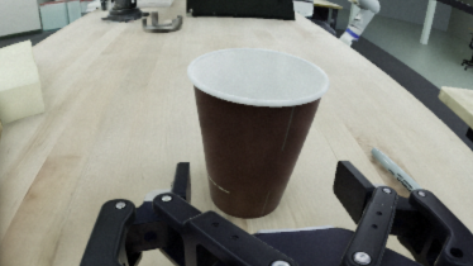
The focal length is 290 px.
How do the pale yellow block near 8,81 and the brown paper cup near 256,105 compare, which is closer to the camera?
1. the pale yellow block
2. the brown paper cup
2. the brown paper cup

Measure longest side of the brown paper cup near 256,105.
1. 0.16 m
2. 0.23 m
3. 0.08 m
4. 0.11 m
4. 0.11 m

Jaw opening for the brown paper cup near 256,105?
1. 0.07 m
2. 0.04 m
1. 0.07 m

